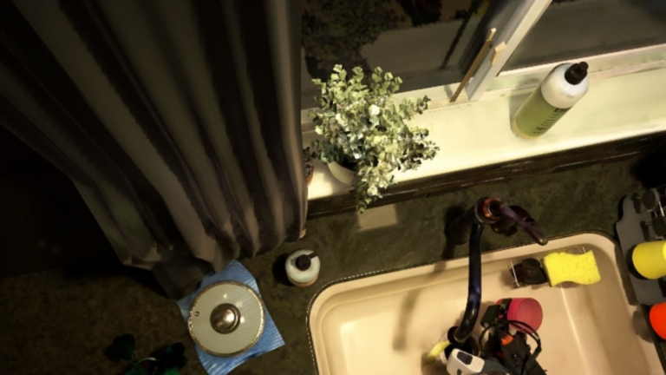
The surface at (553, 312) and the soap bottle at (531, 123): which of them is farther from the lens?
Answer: surface at (553, 312)
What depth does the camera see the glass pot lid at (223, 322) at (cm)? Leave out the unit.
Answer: 107.7
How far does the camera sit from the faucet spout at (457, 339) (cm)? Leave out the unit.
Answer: 93.5
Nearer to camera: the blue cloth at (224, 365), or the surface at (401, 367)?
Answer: blue cloth at (224, 365)
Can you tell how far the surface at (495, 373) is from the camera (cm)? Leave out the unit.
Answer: 97.4
